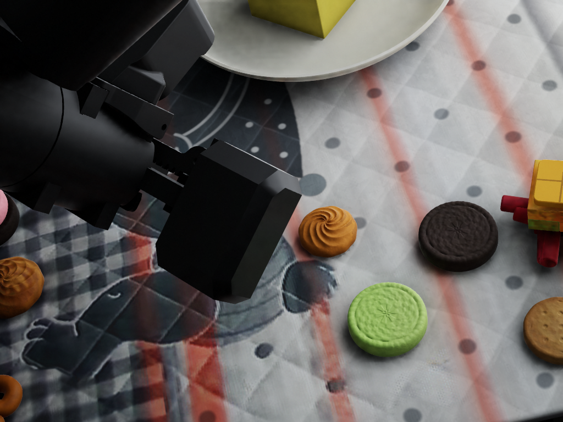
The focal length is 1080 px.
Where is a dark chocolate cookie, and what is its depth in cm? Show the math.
Pixel: (440, 238)
Edge pixels: (418, 236), (497, 236)
Apparent span = 497 - 418 = 79 px
Physical span: about 4.2 cm
Distance = focal length * physical span / apparent span = 1080 * 4.2 / 79 = 57.4 cm
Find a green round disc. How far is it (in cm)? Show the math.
Pixel: (386, 332)
Edge pixels: (348, 327), (426, 311)
Apparent span = sqrt((426 - 348)^2 + (327 - 311)^2) = 80 px
Physical span: about 4.1 cm
Distance = focal length * physical span / apparent span = 1080 * 4.1 / 80 = 55.4 cm
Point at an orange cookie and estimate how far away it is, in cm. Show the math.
Pixel: (325, 232)
Edge pixels: (299, 238), (356, 224)
Apparent span = sqrt((356 - 299)^2 + (238 - 224)^2) = 59 px
Physical span: about 3.3 cm
Distance = focal length * physical span / apparent span = 1080 * 3.3 / 59 = 60.4 cm
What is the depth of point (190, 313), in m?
0.593
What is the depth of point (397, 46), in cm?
65.2
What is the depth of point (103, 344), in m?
0.590
